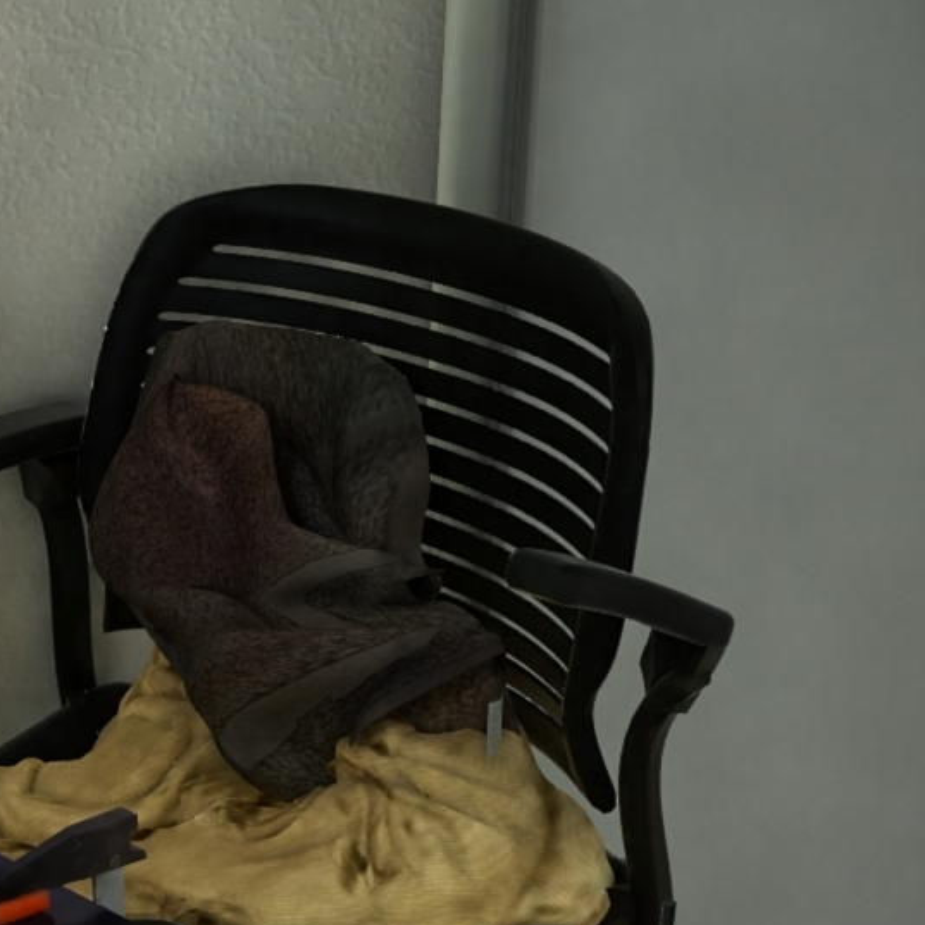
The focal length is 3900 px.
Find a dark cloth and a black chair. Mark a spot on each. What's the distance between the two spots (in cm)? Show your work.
Dark cloth: pixel (283, 608), depth ≈ 267.0 cm
Black chair: pixel (397, 229), depth ≈ 273.1 cm
Offset across the image ≈ 27.8 cm
Depth offset = 273.1 − 267.0 = 6.1 cm
Total distance = √(offset across the image² + depth offset²) = √(27.8² + 6.1²) = 28.5 cm
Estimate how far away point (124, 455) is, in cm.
273.4
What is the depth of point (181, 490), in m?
2.692
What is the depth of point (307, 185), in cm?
275.8
